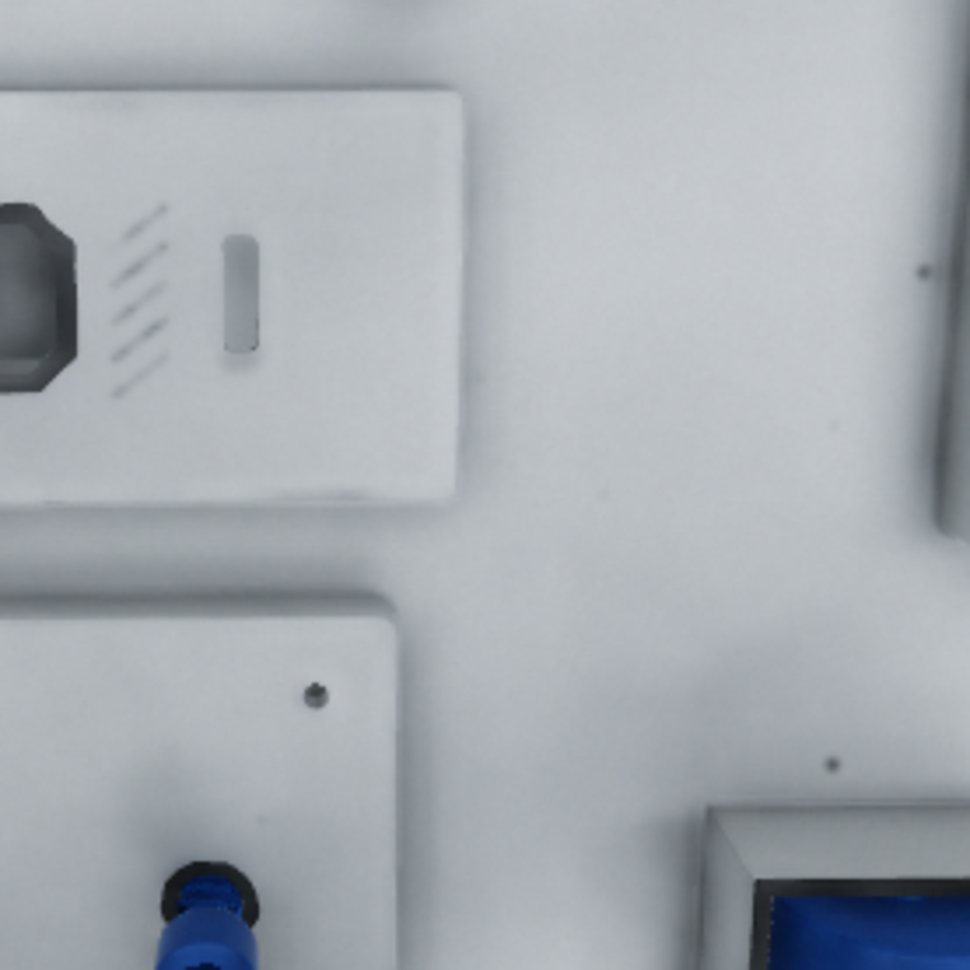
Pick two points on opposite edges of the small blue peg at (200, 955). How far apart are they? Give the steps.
True size: about 1.2 cm
Edges: (157, 955), (259, 955)
Size in pixels = 259 - 157 = 102 px
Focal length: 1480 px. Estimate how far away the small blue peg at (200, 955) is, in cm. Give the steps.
Depth = focal length * true size / size in pixels = 1480 * 1.2 / 102 = 17.4 cm
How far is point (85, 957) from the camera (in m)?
0.196
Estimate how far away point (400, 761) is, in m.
0.201
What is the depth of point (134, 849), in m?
0.193
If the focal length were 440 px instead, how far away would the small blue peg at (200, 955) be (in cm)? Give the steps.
Depth = focal length * true size / size in pixels = 440 * 1.2 / 102 = 5.2 cm
